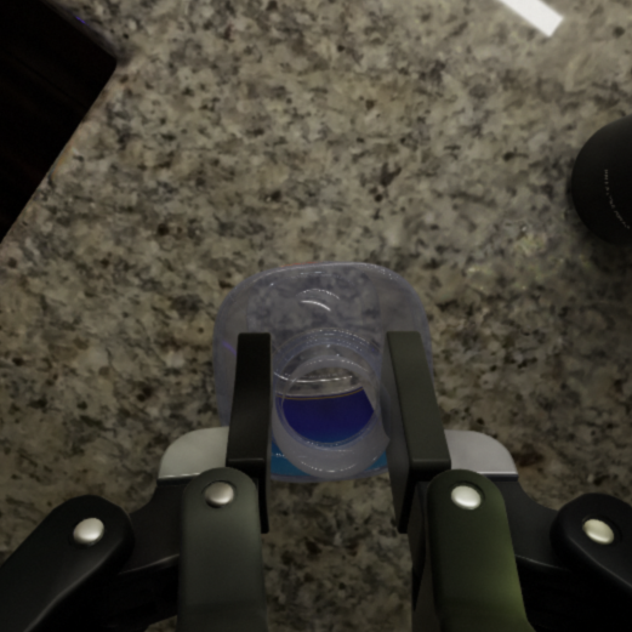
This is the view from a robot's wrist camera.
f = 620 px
Judge whether the spot at pixel 394,238 lies more than 9 inches away from the camera.
[A] No [B] Yes
-> [B] Yes
Looking at this photo, is the spot at pixel 102,450 farther from the camera than the spot at pixel 562,554?
[A] No [B] Yes
-> [B] Yes
Camera-to-spot at pixel 630,399 range?
[A] 14 inches [B] 22 inches
-> [A] 14 inches
I'd like the distance from the camera to the spot at pixel 626,495.
[A] 7 inches [B] 14 inches [C] 4 inches
-> [B] 14 inches
What's the distance from my viewpoint to the spot at pixel 24,237?
[A] 13 inches [B] 6 inches
-> [A] 13 inches
